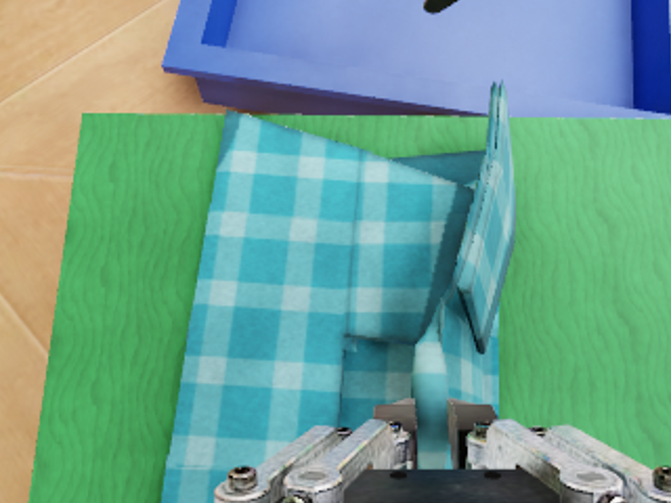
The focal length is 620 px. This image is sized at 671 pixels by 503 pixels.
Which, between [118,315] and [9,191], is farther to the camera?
[9,191]

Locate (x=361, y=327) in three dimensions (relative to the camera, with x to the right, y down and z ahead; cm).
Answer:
(1.4, 4.1, 33.3)

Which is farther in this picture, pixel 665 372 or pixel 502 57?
pixel 502 57

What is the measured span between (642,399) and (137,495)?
27.2 cm

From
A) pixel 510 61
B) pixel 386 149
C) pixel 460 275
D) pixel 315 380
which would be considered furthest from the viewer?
pixel 510 61

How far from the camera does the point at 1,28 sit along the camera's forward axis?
51.4 cm

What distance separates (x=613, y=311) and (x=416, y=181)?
0.449 ft

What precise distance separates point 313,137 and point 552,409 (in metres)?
0.207

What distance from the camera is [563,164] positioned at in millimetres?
384

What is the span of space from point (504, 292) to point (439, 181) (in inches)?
2.94

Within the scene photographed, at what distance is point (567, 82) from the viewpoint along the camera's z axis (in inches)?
19.91

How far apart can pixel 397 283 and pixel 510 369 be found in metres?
0.079

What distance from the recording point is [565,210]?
1.224 feet

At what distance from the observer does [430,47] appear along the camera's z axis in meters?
0.514

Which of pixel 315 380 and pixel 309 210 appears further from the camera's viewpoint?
pixel 309 210

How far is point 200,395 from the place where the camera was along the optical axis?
0.325m

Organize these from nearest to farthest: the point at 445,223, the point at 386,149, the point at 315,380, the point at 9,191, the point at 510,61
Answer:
1. the point at 315,380
2. the point at 445,223
3. the point at 386,149
4. the point at 9,191
5. the point at 510,61

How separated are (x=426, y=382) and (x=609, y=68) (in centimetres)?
40.9

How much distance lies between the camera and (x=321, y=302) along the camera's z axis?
34.1 cm

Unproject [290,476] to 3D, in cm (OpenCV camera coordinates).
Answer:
(-0.8, 4.3, 12.0)

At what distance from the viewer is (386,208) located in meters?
0.359

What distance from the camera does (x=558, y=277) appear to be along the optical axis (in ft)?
1.177

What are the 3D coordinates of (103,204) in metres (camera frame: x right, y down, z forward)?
(-0.133, -0.027, 0.368)
